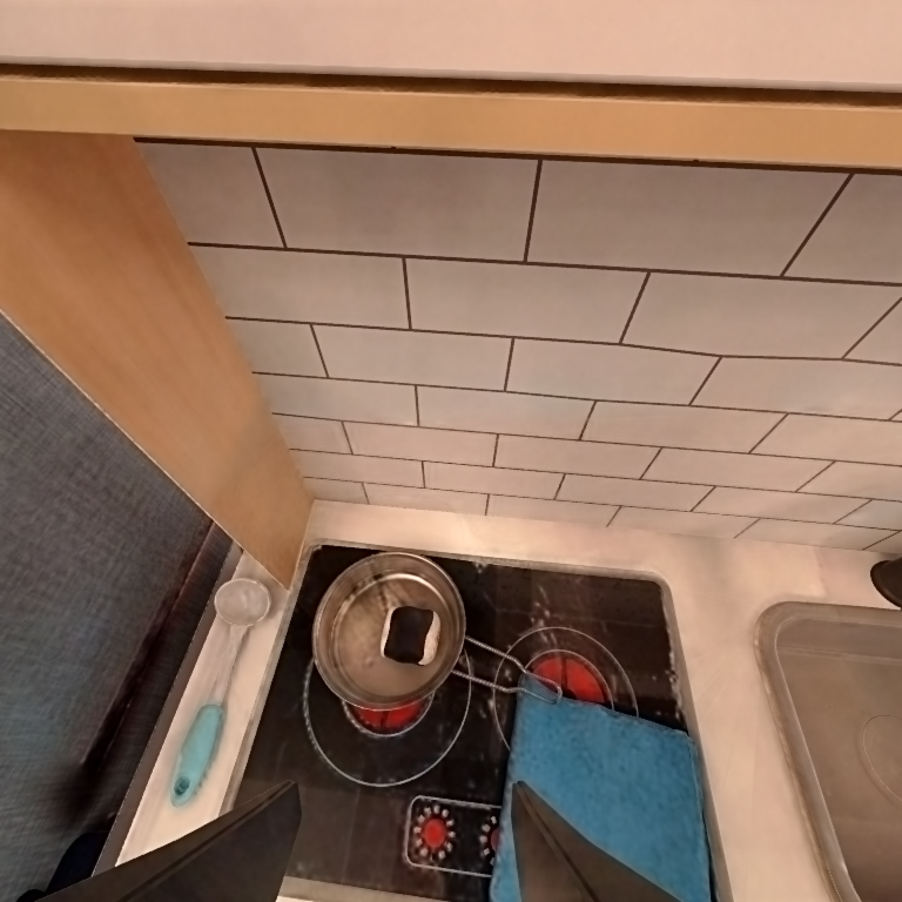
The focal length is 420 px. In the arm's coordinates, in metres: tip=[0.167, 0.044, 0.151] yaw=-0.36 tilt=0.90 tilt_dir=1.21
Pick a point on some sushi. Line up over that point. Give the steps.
Sushi: at (409, 635)
Going straight down, the gripper lands at: (432, 770)
Gap right in the image ~ -0.015 m
Gap up in the image ~ 0.068 m
Image right, in the arm's axes = (cos(yaw), sin(yaw)) = (cos(-0.36), sin(-0.36)) = (0.936, -0.352)
Image up, in the arm's axes = (-sin(yaw), cos(yaw)) = (0.352, 0.936)
Move = gap right * image right + gap up * image up = -0.015 * (0.936, -0.352) + 0.068 * (0.352, 0.936) = (0.010, 0.069) m
Goal = tip + move = (0.167, 0.044) + (0.010, 0.069) = (0.177, 0.113) m
Distance to move = sqrt(0.010**2 + 0.069**2) = 0.070 m
Lined up before the move (within 0.02 m)? 0.070 >= 0.02, so no
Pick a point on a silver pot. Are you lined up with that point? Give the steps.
Silver pot: at (365, 687)
Going straight down, the gripper lands at: (432, 770)
Gap right in the image ~ -0.044 m
Gap up in the image ~ 0.042 m
Image right, in the arm's axes = (cos(yaw), sin(yaw)) = (cos(-0.36), sin(-0.36)) = (0.936, -0.352)
Image up, in the arm's axes = (-sin(yaw), cos(yaw)) = (0.352, 0.936)
Move = gap right * image right + gap up * image up = -0.044 * (0.936, -0.352) + 0.042 * (0.352, 0.936) = (-0.026, 0.055) m
Goal = tip + move = (0.167, 0.044) + (-0.026, 0.055) = (0.141, 0.099) m
Distance to move = sqrt((-0.026)**2 + 0.055**2) = 0.061 m
Lined up (within 0.02 m)? 0.061 >= 0.02, so no
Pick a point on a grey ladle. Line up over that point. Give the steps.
Grey ladle: at (197, 745)
Going straight down, the gripper lands at: (432, 770)
Gap right in the image ~ -0.141 m
Gap up in the image ~ 0.012 m
Image right, in the arm's axes = (cos(yaw), sin(yaw)) = (cos(-0.36), sin(-0.36)) = (0.936, -0.352)
Image up, in the arm's axes = (-sin(yaw), cos(yaw)) = (0.352, 0.936)
Move = gap right * image right + gap up * image up = -0.141 * (0.936, -0.352) + 0.012 * (0.352, 0.936) = (-0.128, 0.061) m
Goal = tip + move = (0.167, 0.044) + (-0.128, 0.061) = (0.039, 0.105) m
Distance to move = sqrt((-0.128)**2 + 0.061**2) = 0.142 m
Lined up before the move (within 0.02 m)? 0.142 >= 0.02, so no
